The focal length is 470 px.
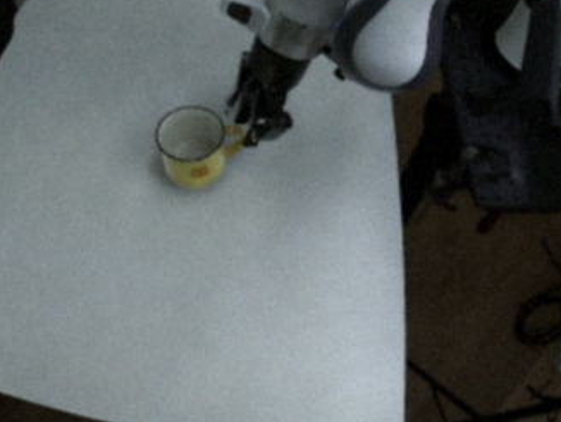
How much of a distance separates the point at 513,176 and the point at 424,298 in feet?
2.560

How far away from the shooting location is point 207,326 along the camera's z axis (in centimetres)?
60.2

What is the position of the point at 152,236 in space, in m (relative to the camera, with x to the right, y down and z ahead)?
(-0.180, 0.039, 0.654)

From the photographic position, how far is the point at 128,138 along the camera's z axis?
72.9cm

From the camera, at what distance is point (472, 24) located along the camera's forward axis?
2.771ft

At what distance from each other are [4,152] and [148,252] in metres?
0.321

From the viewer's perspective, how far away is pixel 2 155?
69.4 centimetres

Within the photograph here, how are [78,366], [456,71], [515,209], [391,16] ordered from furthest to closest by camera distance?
[456,71] > [515,209] > [78,366] > [391,16]

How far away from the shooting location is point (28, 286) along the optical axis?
599 millimetres

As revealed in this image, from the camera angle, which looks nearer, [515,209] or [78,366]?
[78,366]

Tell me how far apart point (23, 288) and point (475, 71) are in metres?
0.831

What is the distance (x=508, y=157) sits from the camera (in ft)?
2.268

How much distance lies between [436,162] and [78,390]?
2.860 feet

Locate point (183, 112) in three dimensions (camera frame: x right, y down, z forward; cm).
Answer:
(-13.9, -14.0, 66.0)

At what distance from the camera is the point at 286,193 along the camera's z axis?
70.4 cm

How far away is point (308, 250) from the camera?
663mm

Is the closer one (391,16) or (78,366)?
(391,16)
